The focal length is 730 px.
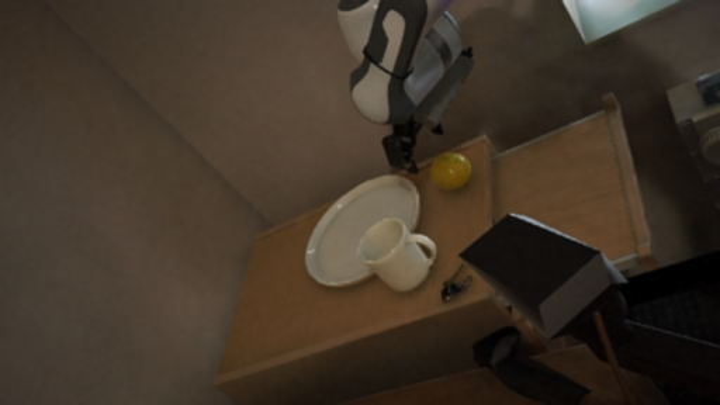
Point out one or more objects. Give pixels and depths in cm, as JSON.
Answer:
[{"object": "yellow fruit", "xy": [446, 168], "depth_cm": 127.4}, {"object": "white mug", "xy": [390, 262], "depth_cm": 115.9}]

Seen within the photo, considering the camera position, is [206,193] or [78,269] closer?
[78,269]

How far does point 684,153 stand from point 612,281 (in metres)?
1.247

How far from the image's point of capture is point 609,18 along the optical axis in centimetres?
135.1

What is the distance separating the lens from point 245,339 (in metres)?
1.404

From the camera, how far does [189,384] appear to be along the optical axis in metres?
1.365

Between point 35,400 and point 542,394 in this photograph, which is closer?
point 542,394

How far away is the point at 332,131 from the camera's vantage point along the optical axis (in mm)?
1549

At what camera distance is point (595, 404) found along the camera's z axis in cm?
94.0

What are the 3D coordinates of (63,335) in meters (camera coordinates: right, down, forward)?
(-0.479, 0.215, 1.178)

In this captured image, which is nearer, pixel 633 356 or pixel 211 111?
pixel 633 356

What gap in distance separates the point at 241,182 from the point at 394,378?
632mm

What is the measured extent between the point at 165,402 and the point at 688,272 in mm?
1217

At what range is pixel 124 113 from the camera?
147.8cm

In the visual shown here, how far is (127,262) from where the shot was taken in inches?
52.92

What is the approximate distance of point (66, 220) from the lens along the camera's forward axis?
126.3cm

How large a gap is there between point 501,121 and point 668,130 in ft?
1.084

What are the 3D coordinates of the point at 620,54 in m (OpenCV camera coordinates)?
(0.483, -0.275, 1.348)
